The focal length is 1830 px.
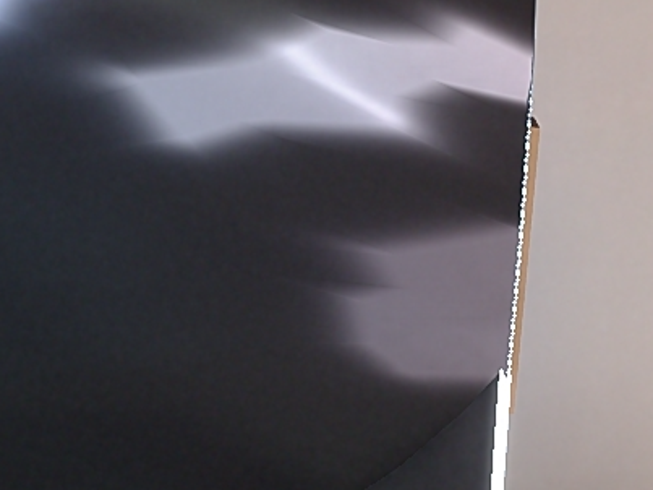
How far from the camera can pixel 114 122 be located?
0.365 feet

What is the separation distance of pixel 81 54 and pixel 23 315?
16 mm

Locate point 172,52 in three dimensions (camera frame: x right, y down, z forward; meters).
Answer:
(-0.010, -0.012, 0.114)

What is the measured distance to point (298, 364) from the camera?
11.4 centimetres

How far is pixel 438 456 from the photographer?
0.12 metres

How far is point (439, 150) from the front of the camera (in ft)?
0.39

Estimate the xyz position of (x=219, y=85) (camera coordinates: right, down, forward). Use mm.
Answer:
(-7, -10, 114)

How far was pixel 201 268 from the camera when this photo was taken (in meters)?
0.11

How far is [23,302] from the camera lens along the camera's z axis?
109 millimetres

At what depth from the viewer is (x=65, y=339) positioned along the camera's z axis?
0.11 m

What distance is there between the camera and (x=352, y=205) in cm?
11.5

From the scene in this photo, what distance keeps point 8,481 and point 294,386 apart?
1.8cm

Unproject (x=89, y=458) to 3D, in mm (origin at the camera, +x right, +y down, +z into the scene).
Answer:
(-14, 13, 111)

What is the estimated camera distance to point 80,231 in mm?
110
